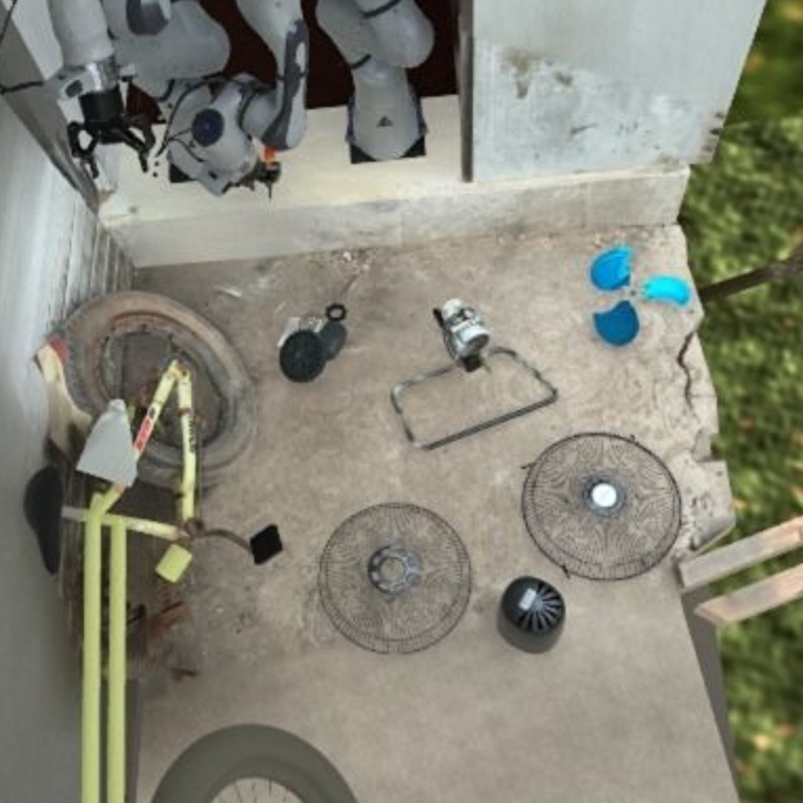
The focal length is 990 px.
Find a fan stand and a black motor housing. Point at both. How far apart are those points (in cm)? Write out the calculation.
Fan stand: pixel (476, 337), depth ≈ 191.6 cm
Black motor housing: pixel (530, 600), depth ≈ 179.5 cm
Offset in the image plane ≈ 48.9 cm
Depth offset = 191.6 - 179.5 = 12.1 cm
Distance = √(offset in the image plane² + depth offset²) = √(48.9² + 12.1²) = 50.4 cm
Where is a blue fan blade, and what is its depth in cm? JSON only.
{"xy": [610, 322], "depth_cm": 215.9}
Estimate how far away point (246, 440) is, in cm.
208.4
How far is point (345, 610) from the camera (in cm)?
194.0
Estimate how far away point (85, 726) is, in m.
1.565
